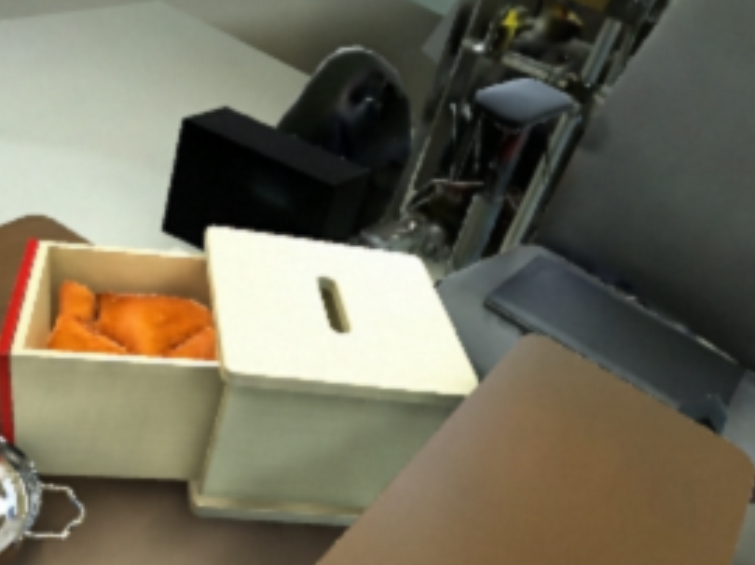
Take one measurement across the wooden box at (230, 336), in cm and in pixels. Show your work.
Physical size ~ 18.0 cm
Opposite edges: (205, 516), (246, 232)
Size in the image = sqrt((246 - 205)**2 + (516 - 232)**2) = 287 px
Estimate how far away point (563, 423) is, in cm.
47.2
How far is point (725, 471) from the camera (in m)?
0.480
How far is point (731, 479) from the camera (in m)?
0.476
